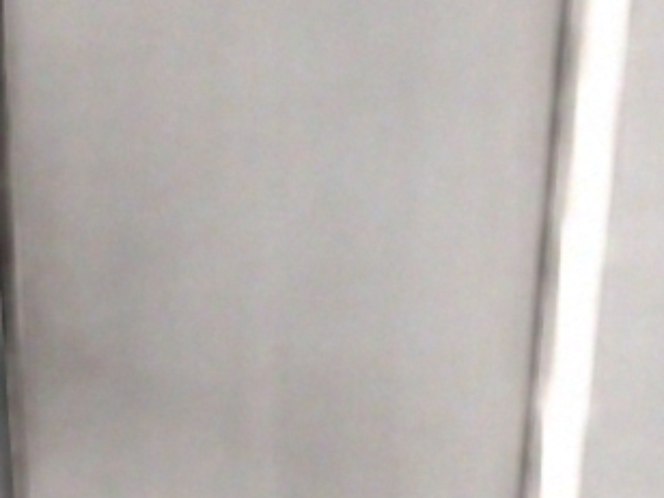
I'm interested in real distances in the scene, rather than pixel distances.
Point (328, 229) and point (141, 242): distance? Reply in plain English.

Straight-line distance, point (328, 229) to point (141, 242): 0.8 cm.

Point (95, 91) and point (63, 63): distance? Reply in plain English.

Straight-line distance, point (95, 91) to point (63, 63): 0.2 cm.

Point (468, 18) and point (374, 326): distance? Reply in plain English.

Straight-line distance, point (468, 18) to point (374, 326): 1.5 cm.

